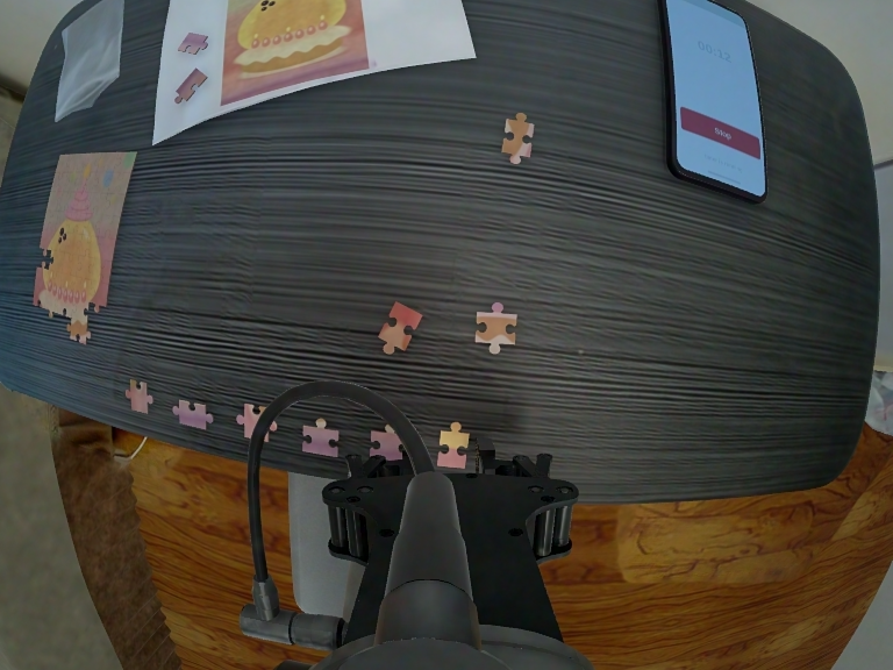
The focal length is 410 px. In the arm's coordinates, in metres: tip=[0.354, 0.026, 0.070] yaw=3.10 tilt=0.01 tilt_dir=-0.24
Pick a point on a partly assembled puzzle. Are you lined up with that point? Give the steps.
Partly assembled puzzle: at (98, 201)
Where the gripper would land: (448, 446)
Gap right in the image ≈ -0.247 m
Gap up in the image ≈ 0.156 m
Image right, in the arm's axes = (cos(yaw), sin(yaw)) = (cos(3.10), sin(3.10)) = (-0.999, 0.042)
Image up, in the arm's axes = (-sin(yaw), cos(yaw)) = (-0.042, -0.999)
Move = gap right * image right + gap up * image up = -0.247 * (-0.999, 0.042) + 0.156 * (-0.042, -0.999) = (0.240, -0.166) m
Target = tip + move = (0.354, 0.026) + (0.240, -0.166) = (0.594, -0.140) m
Length of the move = sqrt(0.240^2 + (-0.166)^2) = 0.292 m
Lined up (within 0.02 m)? 0.292 >= 0.02, so no
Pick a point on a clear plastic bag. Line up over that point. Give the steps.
Clear plastic bag: at (90, 59)
Where the gripper would land: (448, 446)
Gap right in the image ≈ -0.295 m
Gap up in the image ≈ 0.290 m
Image right, in the arm's axes = (cos(yaw), sin(yaw)) = (cos(3.10), sin(3.10)) = (-0.999, 0.042)
Image up, in the arm's axes = (-sin(yaw), cos(yaw)) = (-0.042, -0.999)
Move = gap right * image right + gap up * image up = -0.295 * (-0.999, 0.042) + 0.290 * (-0.042, -0.999) = (0.283, -0.302) m
Target = tip + move = (0.354, 0.026) + (0.283, -0.302) = (0.637, -0.276) m
Length of the move = sqrt(0.283^2 + (-0.302)^2) = 0.414 m
Lined up to begin with (within 0.02 m)? 0.414 >= 0.02, so no
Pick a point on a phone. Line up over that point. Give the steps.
Phone: at (718, 45)
Where the gripper would land: (448, 446)
Gap right in the image ≈ 0.185 m
Gap up in the image ≈ 0.258 m
Image right, in the arm's axes = (cos(yaw), sin(yaw)) = (cos(3.10), sin(3.10)) = (-0.999, 0.042)
Image up, in the arm's axes = (-sin(yaw), cos(yaw)) = (-0.042, -0.999)
Move = gap right * image right + gap up * image up = 0.185 * (-0.999, 0.042) + 0.258 * (-0.042, -0.999) = (-0.196, -0.250) m
Target = tip + move = (0.354, 0.026) + (-0.196, -0.250) = (0.158, -0.224) m
Length of the move = sqrt((-0.196)^2 + (-0.250)^2) = 0.318 m
Lined up to begin with (within 0.02 m)? 0.318 >= 0.02, so no
